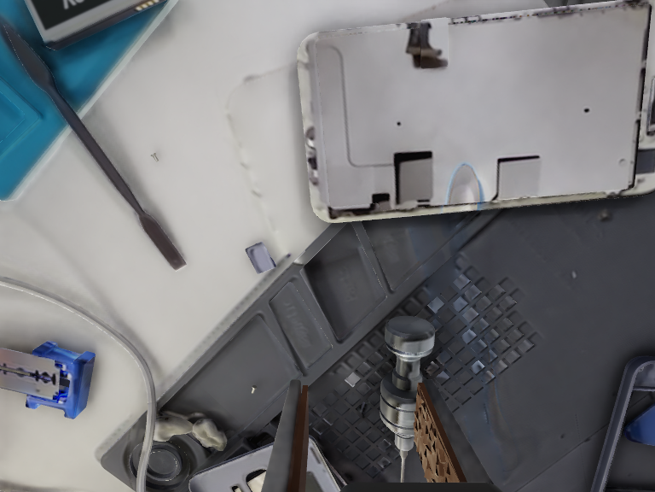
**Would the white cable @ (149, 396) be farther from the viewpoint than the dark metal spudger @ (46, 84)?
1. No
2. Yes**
2.

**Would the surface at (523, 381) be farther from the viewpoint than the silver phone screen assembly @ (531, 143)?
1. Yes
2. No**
1.

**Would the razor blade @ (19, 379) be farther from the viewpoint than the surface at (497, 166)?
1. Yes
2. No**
1.

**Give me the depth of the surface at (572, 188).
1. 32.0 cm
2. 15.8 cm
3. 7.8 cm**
2.

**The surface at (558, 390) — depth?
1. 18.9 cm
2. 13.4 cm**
1.

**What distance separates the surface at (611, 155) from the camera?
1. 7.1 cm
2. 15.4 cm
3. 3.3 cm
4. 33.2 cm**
2.

